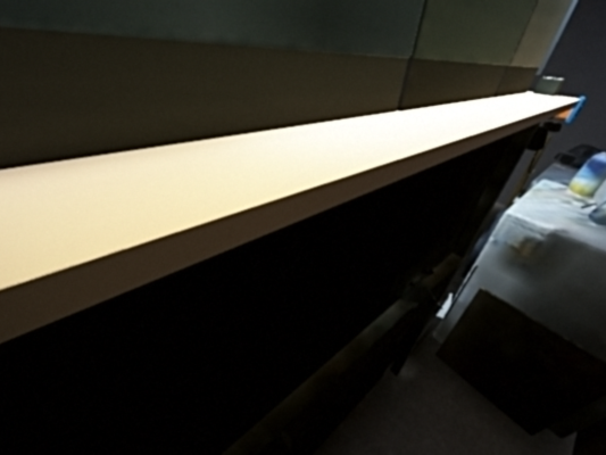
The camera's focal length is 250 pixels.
is the spot at <101, 129> further away than 10 cm from cam Yep
is the spot at <36, 243> further away than 13 cm from cam Nope
is the spot at <204, 229> further away than 5 cm from cam Yep
